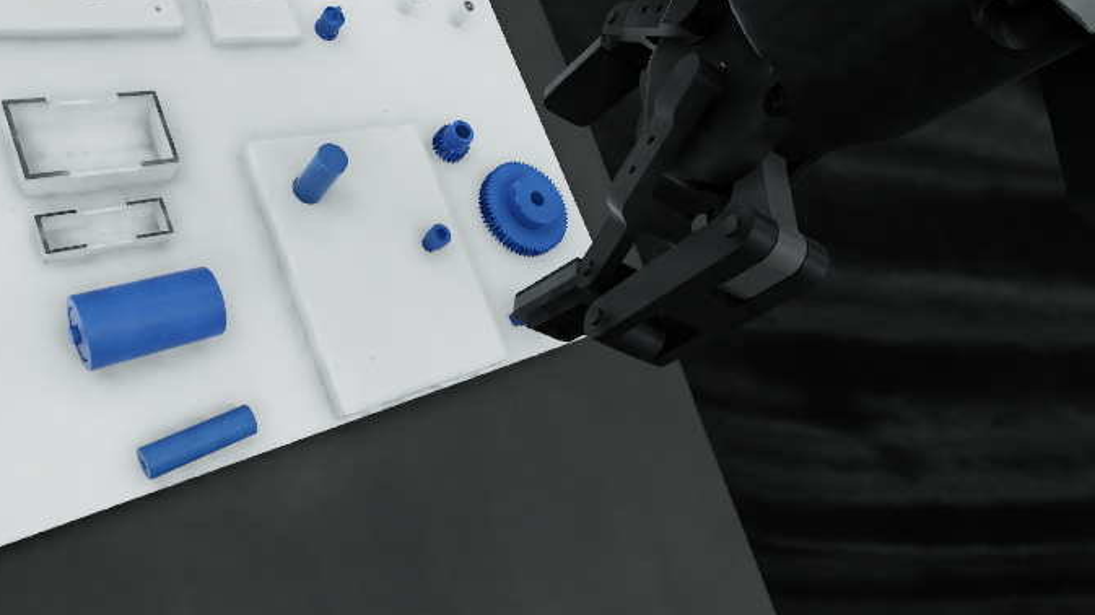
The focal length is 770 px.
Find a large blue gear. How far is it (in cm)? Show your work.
Location: (540, 217)
Edges: (488, 174), (557, 243)
Size in pixels = √((557 − 488)² + (243 − 174)²) = 98 px
Real size ≈ 6.2 cm
Depth = focal length × real size / size in pixels = 770 × 6.2 / 98 = 48.7 cm
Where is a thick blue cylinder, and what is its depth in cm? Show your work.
Location: (142, 326)
Edges: (137, 279), (155, 352)
Size in pixels = √((155 − 137)² + (352 − 279)²) = 75 px
Real size ≈ 3.2 cm
Depth = focal length × real size / size in pixels = 770 × 3.2 / 75 = 32.9 cm
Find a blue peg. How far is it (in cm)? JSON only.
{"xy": [309, 183], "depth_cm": 38.8}
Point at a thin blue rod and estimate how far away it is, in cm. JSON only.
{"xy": [166, 461], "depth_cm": 32.6}
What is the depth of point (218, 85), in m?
0.41
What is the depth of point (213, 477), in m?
0.35
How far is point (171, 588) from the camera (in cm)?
33.0
